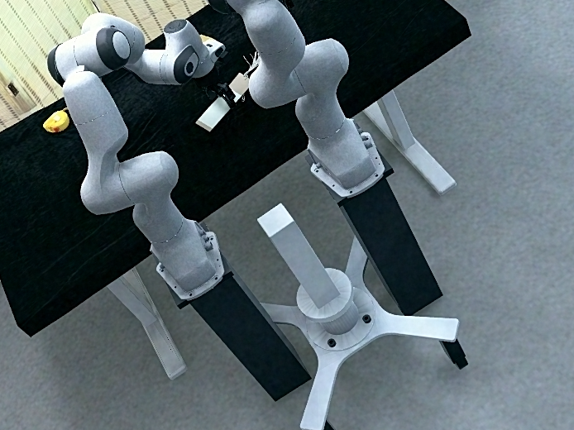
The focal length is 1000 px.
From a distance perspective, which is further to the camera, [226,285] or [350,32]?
[350,32]

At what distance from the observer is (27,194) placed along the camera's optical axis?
3126 mm

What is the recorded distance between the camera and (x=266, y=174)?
9.518 ft

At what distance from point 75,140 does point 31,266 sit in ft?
1.54

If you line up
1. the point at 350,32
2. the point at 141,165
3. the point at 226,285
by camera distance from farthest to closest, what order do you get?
the point at 350,32 → the point at 226,285 → the point at 141,165

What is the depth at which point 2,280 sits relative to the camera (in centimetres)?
294.8

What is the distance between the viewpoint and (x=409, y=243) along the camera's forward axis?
118.00 inches

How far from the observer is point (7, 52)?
10.769ft

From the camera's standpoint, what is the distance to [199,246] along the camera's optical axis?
2.62m

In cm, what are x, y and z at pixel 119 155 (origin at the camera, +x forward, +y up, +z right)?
(307.1, 18.2, -51.7)

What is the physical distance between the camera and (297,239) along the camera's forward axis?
2687 mm

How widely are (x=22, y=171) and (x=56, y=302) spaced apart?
56.5cm

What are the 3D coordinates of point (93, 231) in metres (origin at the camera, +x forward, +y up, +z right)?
(2.925, -0.050, -0.568)

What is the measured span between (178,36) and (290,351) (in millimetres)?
1030

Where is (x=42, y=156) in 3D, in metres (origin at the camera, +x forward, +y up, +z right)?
(3.204, 0.188, -0.790)

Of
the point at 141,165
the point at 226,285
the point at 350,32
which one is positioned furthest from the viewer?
the point at 350,32

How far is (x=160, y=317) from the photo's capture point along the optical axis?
358.5 centimetres

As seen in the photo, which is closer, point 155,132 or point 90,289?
point 90,289

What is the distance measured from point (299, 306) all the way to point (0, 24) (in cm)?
135.5

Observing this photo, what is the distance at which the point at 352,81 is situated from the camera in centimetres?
288.7

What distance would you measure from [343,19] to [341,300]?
852mm

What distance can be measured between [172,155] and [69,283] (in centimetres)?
48.6

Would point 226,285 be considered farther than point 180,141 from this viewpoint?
No
